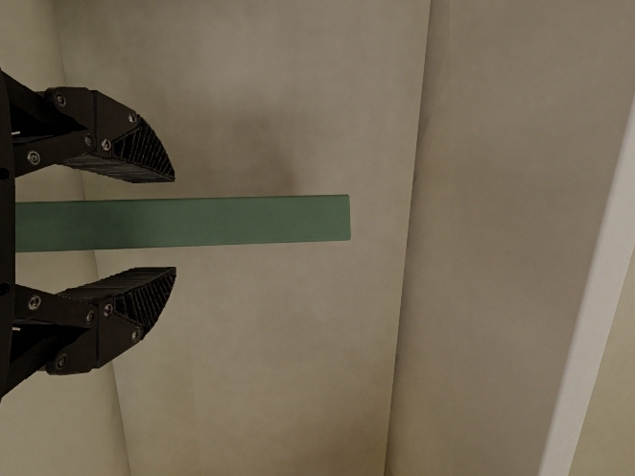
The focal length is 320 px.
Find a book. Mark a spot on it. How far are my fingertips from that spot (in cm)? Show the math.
Where the fingertips would meet: at (156, 224), depth ~ 19.0 cm
Book: at (317, 219), depth ~ 17.4 cm
Forward = object depth - fingertip depth = 17.4 - 19.0 = -1.6 cm
Right of the fingertips ~ 9.4 cm
Down from the fingertips ~ -0.4 cm
Total distance = sqrt(forward**2 + right**2 + down**2) = sqrt((-1.6)**2 + 9.4**2 + (-0.4)**2) = 9.5 cm
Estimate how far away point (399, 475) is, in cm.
41.3
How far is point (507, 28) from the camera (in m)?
0.219
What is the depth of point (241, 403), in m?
0.410
